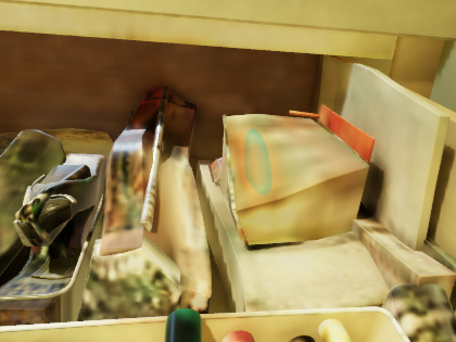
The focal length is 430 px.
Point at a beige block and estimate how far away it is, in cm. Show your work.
Pixel: (281, 161)
Endpoints: (220, 181), (368, 168)
Size in the image = sqrt((368 - 220)**2 + (181 - 168)**2) = 149 px
True size ~ 11.0 cm
Depth = focal length * true size / size in the image = 430 * 11.0 / 149 = 31.7 cm
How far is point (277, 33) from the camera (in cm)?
32.9
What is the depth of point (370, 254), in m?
0.277
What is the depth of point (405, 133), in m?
0.258
